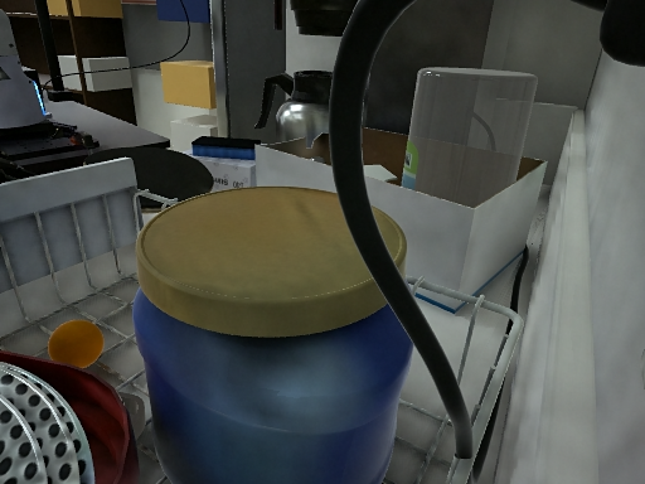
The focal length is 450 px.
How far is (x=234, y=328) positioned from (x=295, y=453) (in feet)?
0.232

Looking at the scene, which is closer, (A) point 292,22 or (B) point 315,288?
(B) point 315,288

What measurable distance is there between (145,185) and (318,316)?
0.463m

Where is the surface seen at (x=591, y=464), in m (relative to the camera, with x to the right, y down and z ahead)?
(0.085, 0.070, 0.141)

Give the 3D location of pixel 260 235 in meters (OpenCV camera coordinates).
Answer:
(-0.035, -0.004, 0.247)

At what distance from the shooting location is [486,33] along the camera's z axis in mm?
626

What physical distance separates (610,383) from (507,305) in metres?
0.354

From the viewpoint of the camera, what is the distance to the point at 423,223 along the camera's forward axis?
45.9cm

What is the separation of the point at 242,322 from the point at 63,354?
229 millimetres

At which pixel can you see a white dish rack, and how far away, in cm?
(72, 213), 44.8 cm

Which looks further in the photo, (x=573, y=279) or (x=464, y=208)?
(x=464, y=208)

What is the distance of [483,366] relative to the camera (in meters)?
0.399

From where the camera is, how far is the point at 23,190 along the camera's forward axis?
0.401m

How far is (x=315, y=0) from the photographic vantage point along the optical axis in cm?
75.7

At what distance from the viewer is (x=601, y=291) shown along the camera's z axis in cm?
21.0

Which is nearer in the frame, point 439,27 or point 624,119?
point 624,119

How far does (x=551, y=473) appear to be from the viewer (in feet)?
0.452

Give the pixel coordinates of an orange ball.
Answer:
(82, 345)

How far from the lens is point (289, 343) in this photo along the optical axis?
7.82 inches
